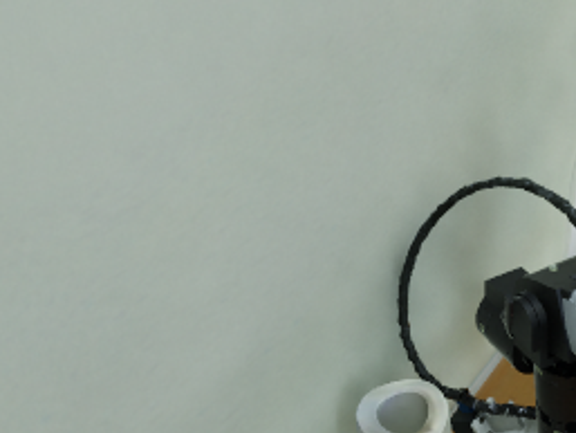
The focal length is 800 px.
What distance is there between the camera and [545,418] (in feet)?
2.088

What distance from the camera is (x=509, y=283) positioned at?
2.184ft

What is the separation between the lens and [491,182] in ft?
1.925

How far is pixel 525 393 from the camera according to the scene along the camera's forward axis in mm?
894

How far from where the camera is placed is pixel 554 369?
0.599 metres

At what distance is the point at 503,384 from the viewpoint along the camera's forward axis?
90.9 centimetres

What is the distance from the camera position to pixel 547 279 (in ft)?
1.838
